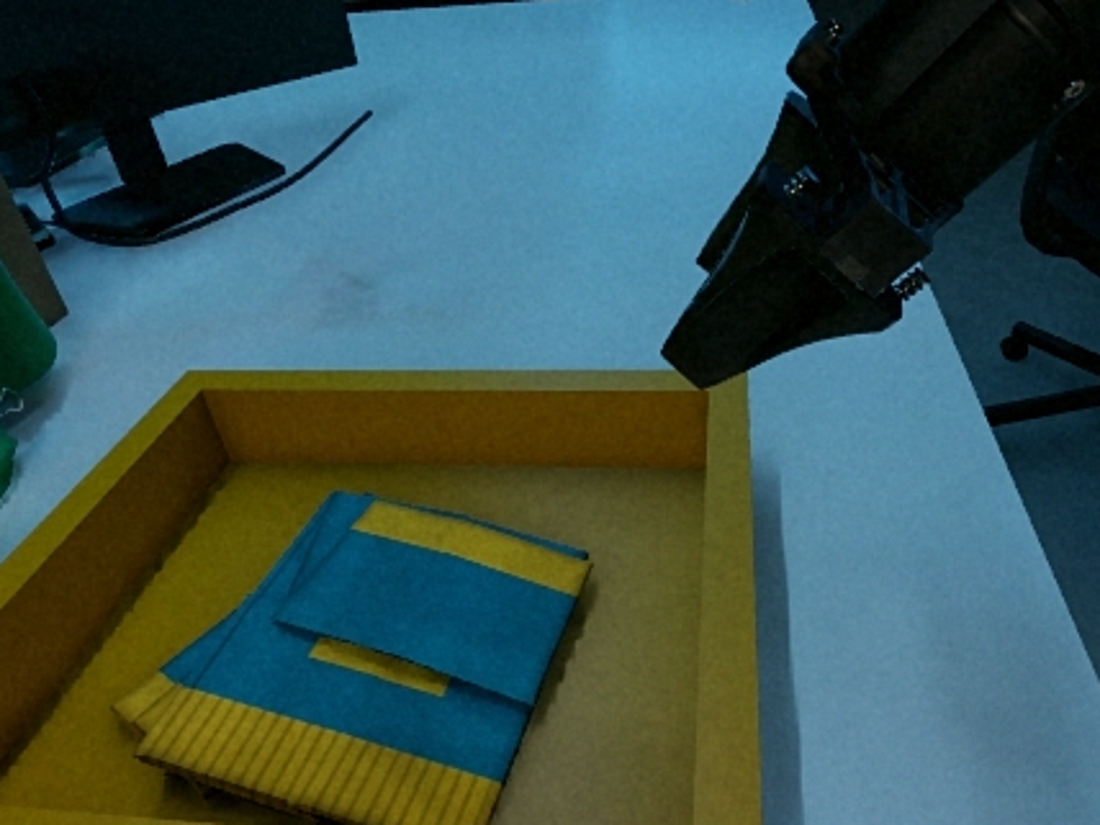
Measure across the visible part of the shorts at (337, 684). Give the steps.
Physical size: about 15.7 cm
Edges: (297, 816), (393, 501)
Apparent size = sqrt((393 - 297)^2 + (816 - 501)^2) = 329 px
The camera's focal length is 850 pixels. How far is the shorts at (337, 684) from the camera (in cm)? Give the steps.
Distance = focal length * physical size / apparent size = 850 * 15.7 / 329 = 40.6 cm
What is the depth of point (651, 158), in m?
0.992
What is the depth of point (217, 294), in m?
0.778
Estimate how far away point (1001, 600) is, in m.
0.414
